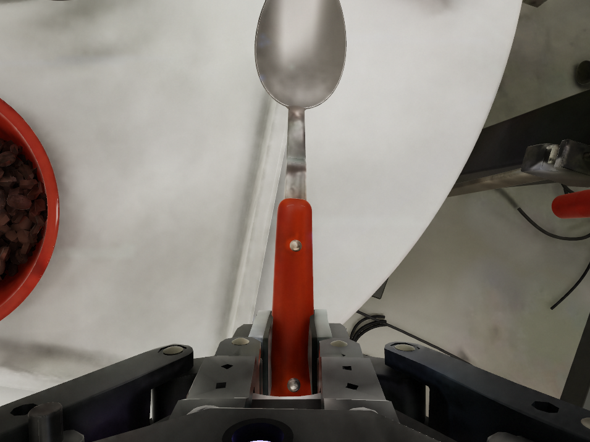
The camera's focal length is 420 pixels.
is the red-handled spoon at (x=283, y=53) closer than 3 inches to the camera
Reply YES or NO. NO
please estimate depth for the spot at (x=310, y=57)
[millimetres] Looks like 195 millimetres.
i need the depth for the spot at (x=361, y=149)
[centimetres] Depth: 32.4 centimetres.
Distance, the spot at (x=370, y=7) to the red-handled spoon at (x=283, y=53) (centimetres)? The distance is about 16.9 centimetres.
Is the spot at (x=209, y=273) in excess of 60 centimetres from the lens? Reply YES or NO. NO
